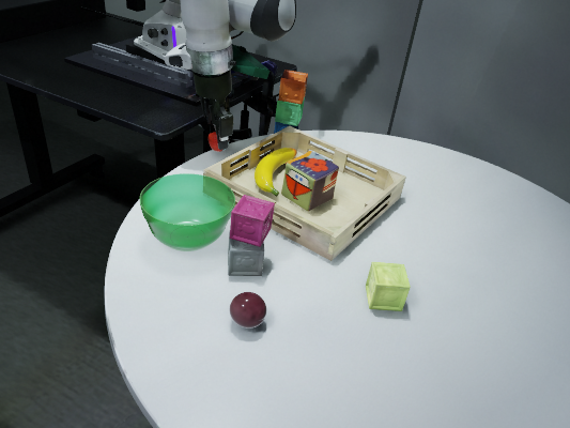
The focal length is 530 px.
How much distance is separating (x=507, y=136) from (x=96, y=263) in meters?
1.627

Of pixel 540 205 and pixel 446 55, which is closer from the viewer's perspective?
pixel 540 205

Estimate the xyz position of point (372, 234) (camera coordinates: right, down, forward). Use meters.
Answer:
(0.165, 0.039, 0.985)

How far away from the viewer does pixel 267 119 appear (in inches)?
59.86

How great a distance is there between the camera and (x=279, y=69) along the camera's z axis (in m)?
1.570

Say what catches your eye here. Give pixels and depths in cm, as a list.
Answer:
- orange block (293, 79): 114.5 cm
- colourful activity cube (302, 177): 98.7 cm
- green bowl (183, 217): 94.6 cm
- lime green block (384, 284): 79.5 cm
- yellow banana (267, 170): 105.7 cm
- pink block (248, 222): 81.7 cm

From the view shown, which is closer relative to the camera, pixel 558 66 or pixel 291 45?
pixel 558 66

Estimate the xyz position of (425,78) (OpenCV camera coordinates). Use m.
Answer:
(0.568, -0.548, 2.099)

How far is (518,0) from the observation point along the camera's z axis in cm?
180.3

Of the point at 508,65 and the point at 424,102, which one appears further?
the point at 424,102

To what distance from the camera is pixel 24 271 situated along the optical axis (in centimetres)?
184.6

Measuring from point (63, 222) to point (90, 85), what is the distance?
87.8 cm

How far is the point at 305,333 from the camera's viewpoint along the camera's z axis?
770 millimetres

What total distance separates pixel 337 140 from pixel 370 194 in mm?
242

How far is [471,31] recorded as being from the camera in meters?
1.929

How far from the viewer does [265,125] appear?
153.4 centimetres

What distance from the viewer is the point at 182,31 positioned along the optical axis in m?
1.343

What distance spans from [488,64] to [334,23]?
65.4cm
